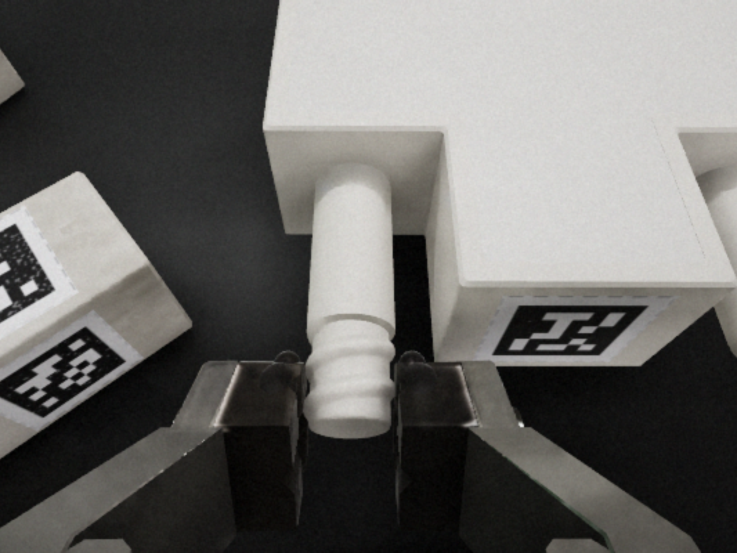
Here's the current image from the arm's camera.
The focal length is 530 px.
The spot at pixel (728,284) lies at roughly 7.5 cm from the camera.
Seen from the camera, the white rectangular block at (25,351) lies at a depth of 9.5 cm.
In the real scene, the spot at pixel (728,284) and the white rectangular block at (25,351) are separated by 11.4 cm, point to point.
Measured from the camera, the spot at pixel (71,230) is 10.4 cm away.
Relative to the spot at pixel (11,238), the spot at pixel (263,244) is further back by 3.6 cm.
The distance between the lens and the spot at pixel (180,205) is 14.5 cm.
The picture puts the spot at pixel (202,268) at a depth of 13.5 cm.
